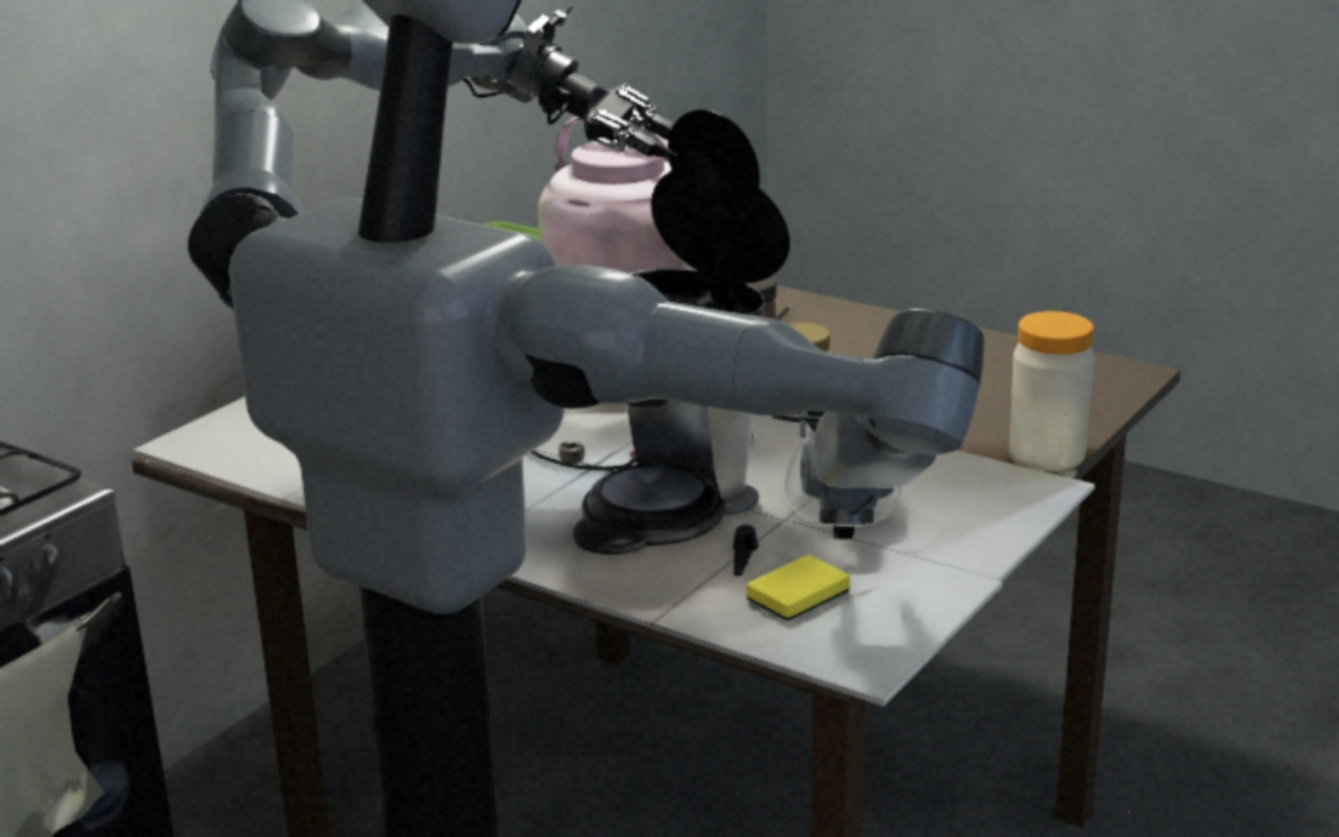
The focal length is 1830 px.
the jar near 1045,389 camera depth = 247 centimeters
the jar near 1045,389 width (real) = 10 centimeters
